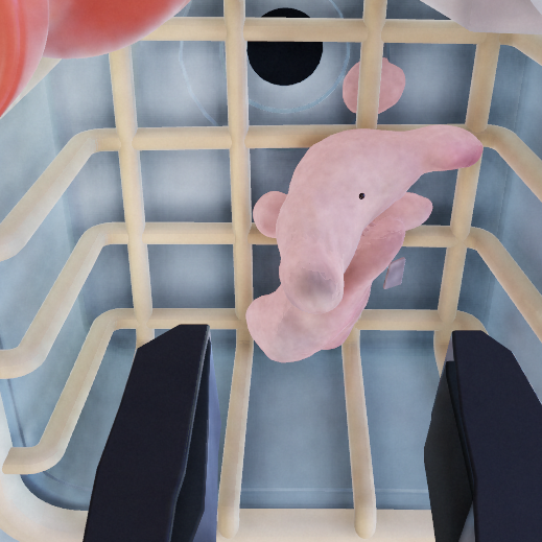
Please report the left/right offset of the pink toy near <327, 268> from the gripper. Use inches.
Right: 0.1in
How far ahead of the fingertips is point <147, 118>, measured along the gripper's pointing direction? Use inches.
Around 2.9in
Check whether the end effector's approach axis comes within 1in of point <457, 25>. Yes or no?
No
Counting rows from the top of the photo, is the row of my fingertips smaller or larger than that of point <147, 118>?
Larger
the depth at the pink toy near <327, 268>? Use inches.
Around 6.1in
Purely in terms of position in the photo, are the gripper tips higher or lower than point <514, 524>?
Higher
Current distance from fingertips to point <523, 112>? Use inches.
Around 3.4in
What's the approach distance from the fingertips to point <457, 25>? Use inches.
Around 2.8in
